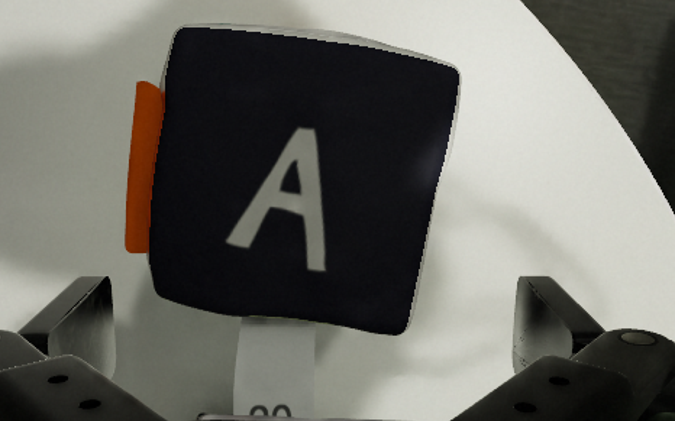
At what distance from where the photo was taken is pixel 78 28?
1.117ft

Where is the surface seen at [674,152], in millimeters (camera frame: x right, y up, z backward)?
(489, 84, -1086)

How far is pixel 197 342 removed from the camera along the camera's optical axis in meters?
0.370

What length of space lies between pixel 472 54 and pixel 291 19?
0.276 ft

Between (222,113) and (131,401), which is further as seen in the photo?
(222,113)

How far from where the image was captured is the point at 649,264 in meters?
0.359

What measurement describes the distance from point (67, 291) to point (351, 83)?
3.44 inches

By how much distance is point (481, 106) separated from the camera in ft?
1.133

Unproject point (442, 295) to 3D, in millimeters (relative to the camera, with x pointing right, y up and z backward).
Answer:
(51, -42, -364)

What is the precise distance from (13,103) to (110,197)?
0.062m

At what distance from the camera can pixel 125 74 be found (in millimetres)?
345

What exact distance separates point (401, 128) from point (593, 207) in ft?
0.634

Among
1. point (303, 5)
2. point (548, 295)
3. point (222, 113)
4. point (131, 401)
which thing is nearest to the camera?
point (131, 401)

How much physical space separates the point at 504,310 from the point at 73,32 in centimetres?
24.4

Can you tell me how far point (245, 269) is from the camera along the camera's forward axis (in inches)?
7.81

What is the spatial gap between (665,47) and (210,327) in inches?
35.94

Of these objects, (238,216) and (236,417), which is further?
(238,216)

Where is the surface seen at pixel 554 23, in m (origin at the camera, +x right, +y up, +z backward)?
(0.305, 0.263, -1.050)

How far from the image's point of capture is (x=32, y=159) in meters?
0.353

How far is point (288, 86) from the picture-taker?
189 mm

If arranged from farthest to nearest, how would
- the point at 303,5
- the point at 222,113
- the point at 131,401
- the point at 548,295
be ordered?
the point at 303,5 > the point at 222,113 > the point at 548,295 > the point at 131,401

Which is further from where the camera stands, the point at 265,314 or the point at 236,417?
the point at 265,314

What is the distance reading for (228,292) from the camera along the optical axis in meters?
0.200
